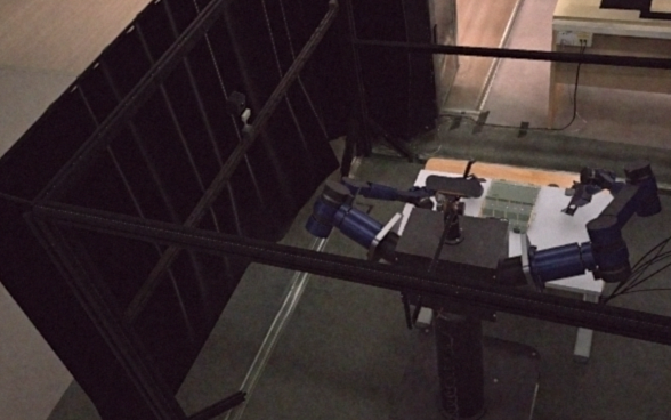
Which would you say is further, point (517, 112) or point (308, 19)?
point (517, 112)

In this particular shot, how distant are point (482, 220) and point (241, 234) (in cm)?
176.8

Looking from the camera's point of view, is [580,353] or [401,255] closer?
[401,255]

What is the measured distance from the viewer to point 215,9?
250.6cm

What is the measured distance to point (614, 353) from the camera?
316.9 cm

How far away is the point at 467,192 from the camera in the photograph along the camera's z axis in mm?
1969

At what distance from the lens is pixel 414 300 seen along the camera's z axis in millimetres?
2209

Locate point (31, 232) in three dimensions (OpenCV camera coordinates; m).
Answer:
(-0.922, 0.067, 2.200)

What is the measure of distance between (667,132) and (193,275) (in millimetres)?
2715

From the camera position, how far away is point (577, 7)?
3.724 meters

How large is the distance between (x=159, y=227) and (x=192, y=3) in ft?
4.269

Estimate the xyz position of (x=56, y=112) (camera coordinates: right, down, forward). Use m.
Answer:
(-0.870, -0.304, 2.260)

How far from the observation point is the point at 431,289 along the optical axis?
60.24 inches

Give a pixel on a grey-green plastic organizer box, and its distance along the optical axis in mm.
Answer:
(520,202), 2880 mm

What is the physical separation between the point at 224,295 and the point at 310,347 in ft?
1.729

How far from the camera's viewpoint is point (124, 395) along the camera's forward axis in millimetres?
2827

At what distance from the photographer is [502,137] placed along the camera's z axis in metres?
4.245

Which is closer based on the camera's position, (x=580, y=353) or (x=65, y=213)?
(x=65, y=213)
